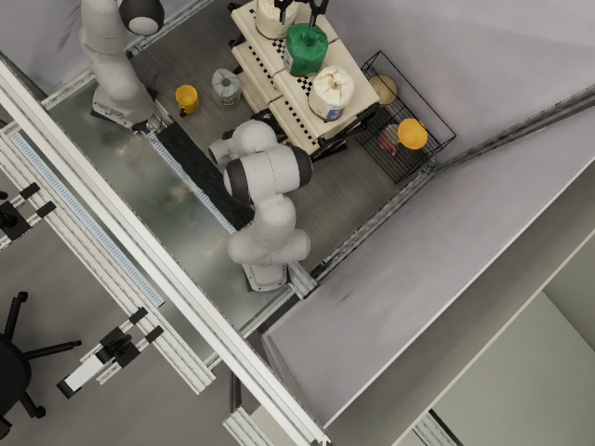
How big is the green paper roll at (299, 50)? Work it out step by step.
Real span ≈ 12.3 cm
Opposite edges: (284, 50), (327, 50)
Span in the image = 327 − 284 = 43 px
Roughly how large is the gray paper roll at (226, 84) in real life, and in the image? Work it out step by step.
Real span ≈ 14.2 cm
Opposite edges: (226, 69), (226, 107)
Span in the image = 107 − 69 = 38 px
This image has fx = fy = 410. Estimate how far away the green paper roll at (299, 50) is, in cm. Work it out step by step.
Distance from the camera = focal length × real span ÷ span in the image = 410 × 12.3 ÷ 43 = 117.3 cm
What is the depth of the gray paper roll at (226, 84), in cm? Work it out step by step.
Distance from the camera = focal length × real span ÷ span in the image = 410 × 14.2 ÷ 38 = 153.2 cm
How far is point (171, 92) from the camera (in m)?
1.623
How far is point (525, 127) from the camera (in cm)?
124.5
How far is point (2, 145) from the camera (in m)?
1.506
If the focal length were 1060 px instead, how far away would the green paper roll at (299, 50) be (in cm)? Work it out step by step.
Distance from the camera = focal length × real span ÷ span in the image = 1060 × 12.3 ÷ 43 = 303.2 cm
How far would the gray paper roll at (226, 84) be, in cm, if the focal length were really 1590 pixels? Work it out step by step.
Distance from the camera = focal length × real span ÷ span in the image = 1590 × 14.2 ÷ 38 = 594.2 cm
